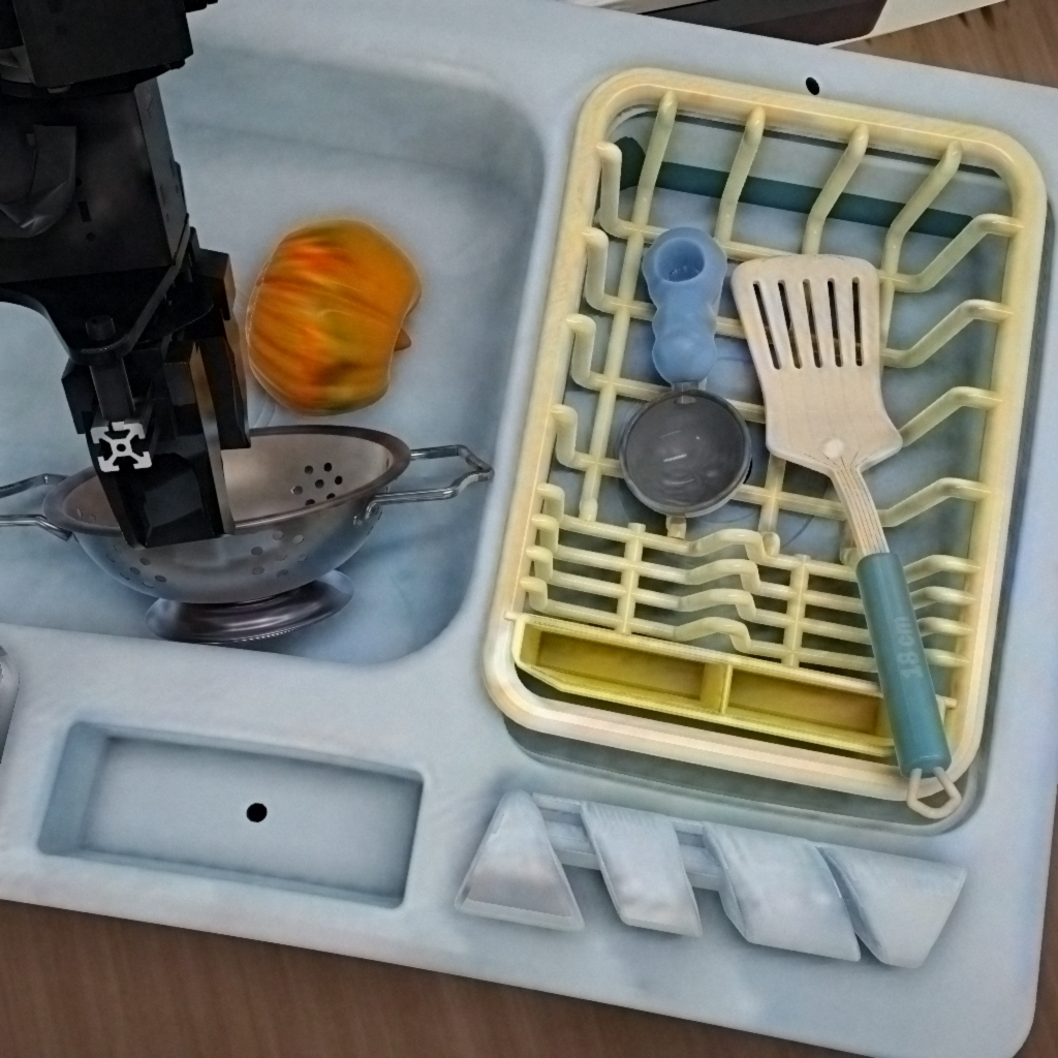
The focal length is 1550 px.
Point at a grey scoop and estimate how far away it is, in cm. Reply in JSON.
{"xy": [679, 448], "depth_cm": 45.9}
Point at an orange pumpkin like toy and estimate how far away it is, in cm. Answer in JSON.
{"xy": [316, 280], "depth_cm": 45.4}
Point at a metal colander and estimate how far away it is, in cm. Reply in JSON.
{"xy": [304, 541], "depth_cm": 39.6}
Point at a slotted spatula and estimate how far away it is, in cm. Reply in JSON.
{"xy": [843, 423], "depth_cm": 45.2}
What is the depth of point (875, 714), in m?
0.44
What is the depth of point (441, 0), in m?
0.44
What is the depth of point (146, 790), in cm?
43.3
